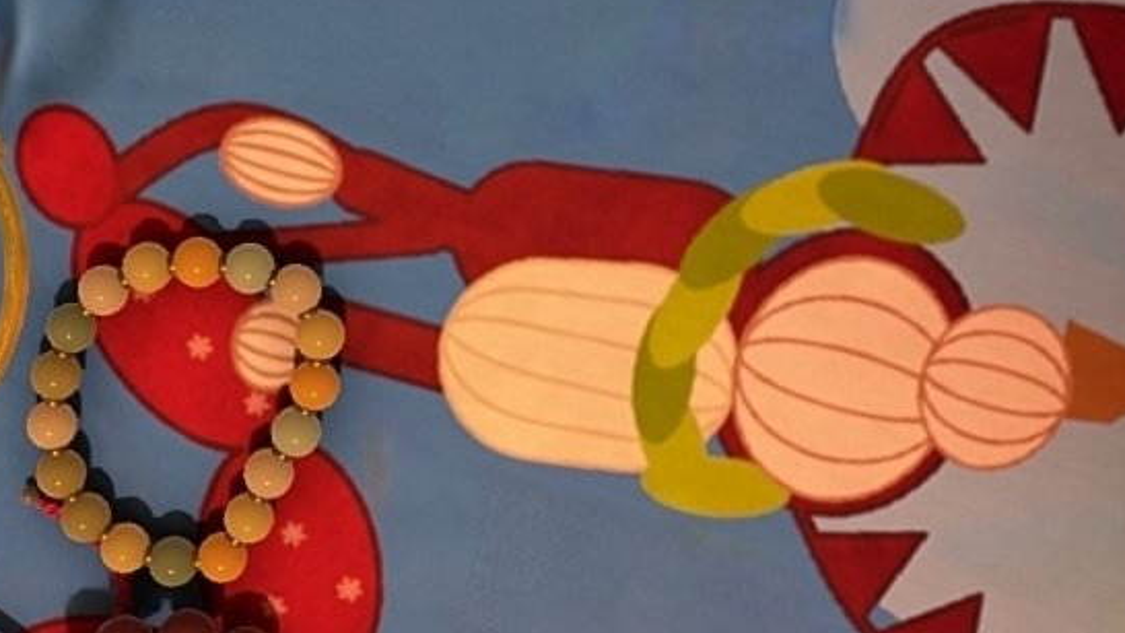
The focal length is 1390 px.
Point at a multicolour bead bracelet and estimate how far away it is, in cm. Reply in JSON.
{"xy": [277, 477], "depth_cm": 25.3}
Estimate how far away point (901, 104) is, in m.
0.246
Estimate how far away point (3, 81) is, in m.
0.257
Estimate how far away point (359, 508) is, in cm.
26.2
